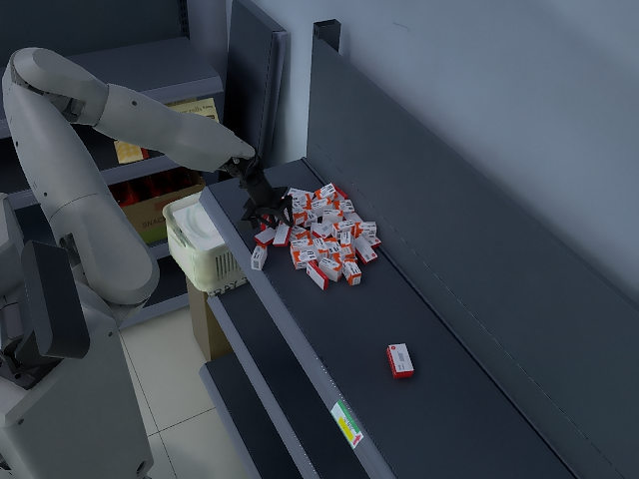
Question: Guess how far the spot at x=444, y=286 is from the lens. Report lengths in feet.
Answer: The distance from the camera to the spot at x=444, y=286 comes out to 4.3 ft.

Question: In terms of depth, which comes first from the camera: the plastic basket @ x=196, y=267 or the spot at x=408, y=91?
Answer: In the depth comparison of the plastic basket @ x=196, y=267 and the spot at x=408, y=91, the closer one is the spot at x=408, y=91.

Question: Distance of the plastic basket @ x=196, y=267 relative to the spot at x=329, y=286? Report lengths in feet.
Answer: The plastic basket @ x=196, y=267 lies at a distance from the spot at x=329, y=286 of about 2.0 ft.

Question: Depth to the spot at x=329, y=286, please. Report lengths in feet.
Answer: The spot at x=329, y=286 sits 4.6 ft from the camera.

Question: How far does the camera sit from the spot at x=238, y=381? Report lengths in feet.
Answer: The depth at the spot at x=238, y=381 is 6.9 ft.

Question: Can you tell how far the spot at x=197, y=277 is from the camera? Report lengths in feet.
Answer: The spot at x=197, y=277 lies at roughly 6.2 ft from the camera.

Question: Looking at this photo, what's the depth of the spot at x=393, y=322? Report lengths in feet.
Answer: From the lens, the spot at x=393, y=322 is about 4.4 ft away.

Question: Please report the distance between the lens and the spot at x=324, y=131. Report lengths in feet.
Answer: The spot at x=324, y=131 appears at a camera distance of 5.3 ft.

